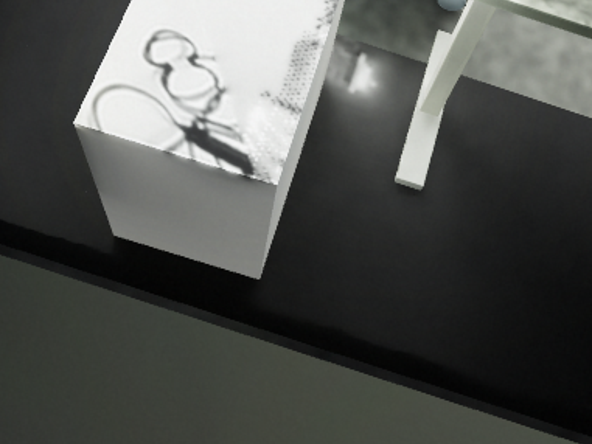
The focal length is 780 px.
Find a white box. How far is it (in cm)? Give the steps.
Location: (252, 59)
Opposite edges: (111, 41), (315, 107)
Span in pixels = sqrt((315 - 111)^2 + (107 - 41)^2) = 214 px
Real span: about 40.2 cm
Depth = focal length * real span / span in pixels = 780 * 40.2 / 214 = 146.5 cm
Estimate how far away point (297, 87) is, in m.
1.359
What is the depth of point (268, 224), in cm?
145.5
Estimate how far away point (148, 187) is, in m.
1.447
